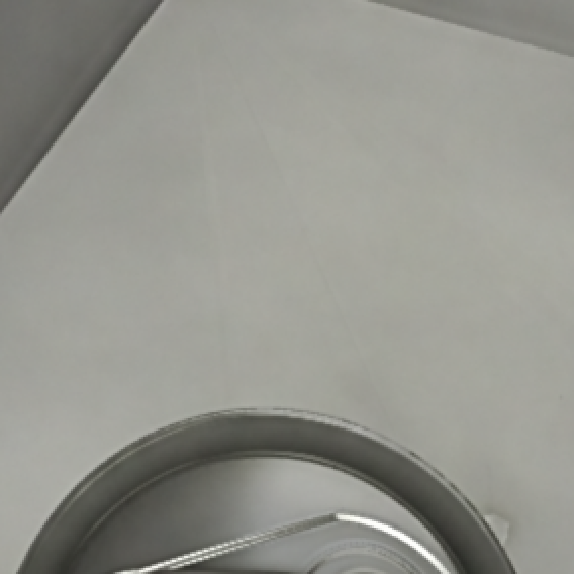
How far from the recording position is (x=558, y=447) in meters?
0.406

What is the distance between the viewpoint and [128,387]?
0.404 m

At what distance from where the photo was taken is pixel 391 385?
0.420m

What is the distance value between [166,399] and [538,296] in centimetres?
22.4

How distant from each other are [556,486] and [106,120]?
13.89 inches

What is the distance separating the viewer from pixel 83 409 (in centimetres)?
39.3

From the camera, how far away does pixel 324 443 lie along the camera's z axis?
94 millimetres

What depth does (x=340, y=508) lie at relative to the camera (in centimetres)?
8.9

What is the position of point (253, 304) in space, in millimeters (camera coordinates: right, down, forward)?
(-19, 11, 445)

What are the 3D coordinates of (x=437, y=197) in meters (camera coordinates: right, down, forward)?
(0.094, -0.055, 0.512)

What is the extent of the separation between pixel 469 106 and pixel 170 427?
1.705 ft

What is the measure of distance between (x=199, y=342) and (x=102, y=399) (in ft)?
0.199

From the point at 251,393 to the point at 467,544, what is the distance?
32.6 centimetres

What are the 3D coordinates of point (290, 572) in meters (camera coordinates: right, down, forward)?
(0.000, 0.031, 0.083)

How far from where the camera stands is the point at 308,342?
1.418 ft

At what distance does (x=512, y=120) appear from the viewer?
0.565 m

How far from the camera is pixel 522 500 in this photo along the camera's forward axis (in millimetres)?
386
